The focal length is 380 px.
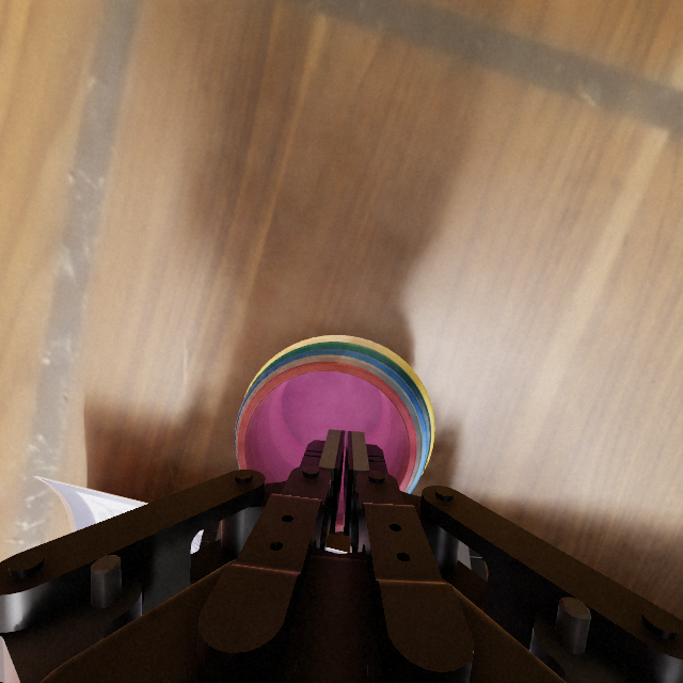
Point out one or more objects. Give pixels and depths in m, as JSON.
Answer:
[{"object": "blue cup", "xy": [377, 364], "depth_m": 0.151}]

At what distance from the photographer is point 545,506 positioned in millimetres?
223

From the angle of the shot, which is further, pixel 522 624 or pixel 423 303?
pixel 423 303

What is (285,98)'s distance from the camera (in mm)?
186

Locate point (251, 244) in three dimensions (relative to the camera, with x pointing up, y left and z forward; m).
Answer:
(0.050, 0.047, 0.198)

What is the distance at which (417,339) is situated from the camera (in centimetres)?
20.6

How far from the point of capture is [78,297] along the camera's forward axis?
0.204m

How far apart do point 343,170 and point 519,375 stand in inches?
5.62

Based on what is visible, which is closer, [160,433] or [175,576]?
[175,576]

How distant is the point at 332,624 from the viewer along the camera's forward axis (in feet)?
0.208

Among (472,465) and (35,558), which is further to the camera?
(472,465)

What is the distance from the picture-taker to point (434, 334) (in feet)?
0.675

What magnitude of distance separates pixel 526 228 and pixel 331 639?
0.643ft

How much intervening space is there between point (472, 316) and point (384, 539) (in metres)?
0.150

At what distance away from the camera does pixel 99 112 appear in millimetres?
188

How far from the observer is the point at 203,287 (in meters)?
0.202

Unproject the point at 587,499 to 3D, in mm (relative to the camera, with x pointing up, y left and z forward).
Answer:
(-92, -142, 222)

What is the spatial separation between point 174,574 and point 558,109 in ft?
0.788
